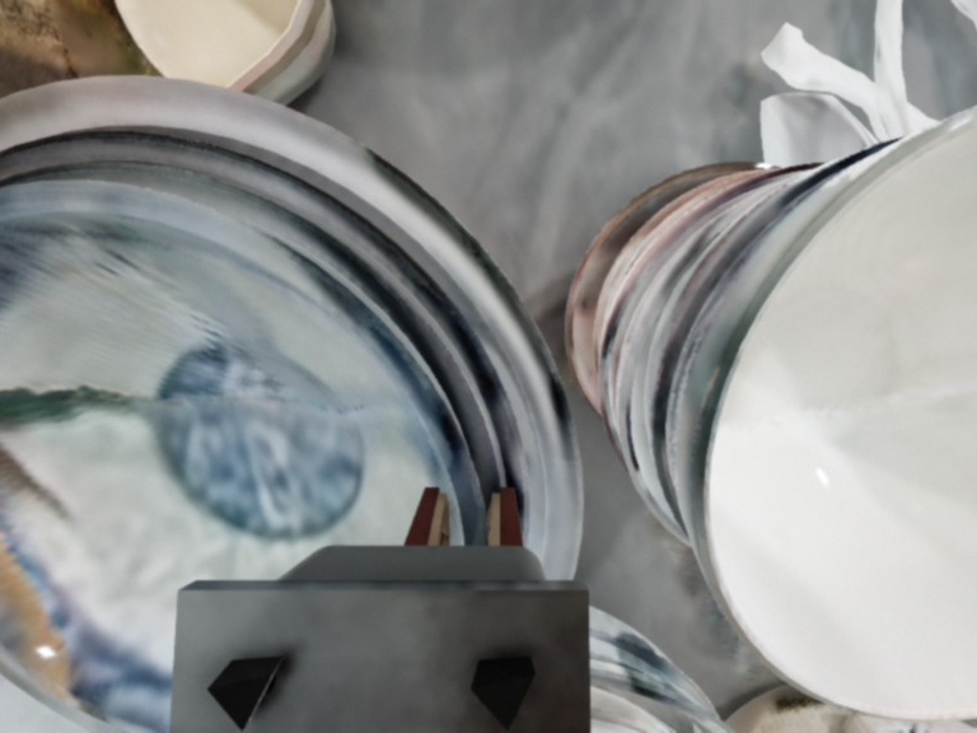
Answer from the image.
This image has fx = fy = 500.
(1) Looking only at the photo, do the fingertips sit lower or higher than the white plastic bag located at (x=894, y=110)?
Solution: Lower
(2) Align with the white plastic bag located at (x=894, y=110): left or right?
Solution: Right
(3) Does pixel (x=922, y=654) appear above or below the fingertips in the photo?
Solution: Below
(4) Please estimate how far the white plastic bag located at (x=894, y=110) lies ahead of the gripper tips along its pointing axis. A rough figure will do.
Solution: About 13 centimeters
